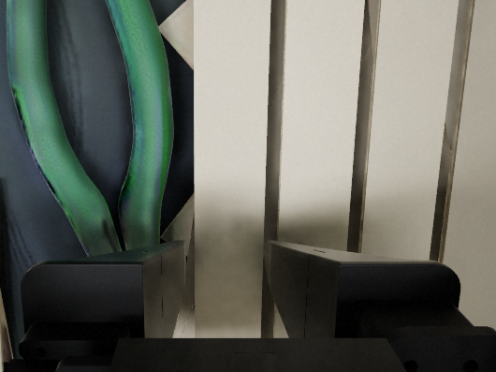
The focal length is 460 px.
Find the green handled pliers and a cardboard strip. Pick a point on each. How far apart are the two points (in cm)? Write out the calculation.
Green handled pliers: pixel (148, 66), depth ≈ 16.7 cm
Cardboard strip: pixel (218, 131), depth ≈ 16.8 cm
Difference in the image plane ≈ 3.4 cm
Depth difference = 16.8 − 16.7 = 0.1 cm
Total distance = √(difference in the image plane² + depth difference²) = √(3.4² + 0.1²) = 3.4 cm
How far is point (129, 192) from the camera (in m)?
0.179
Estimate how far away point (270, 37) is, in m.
0.173
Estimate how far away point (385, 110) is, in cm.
16.6
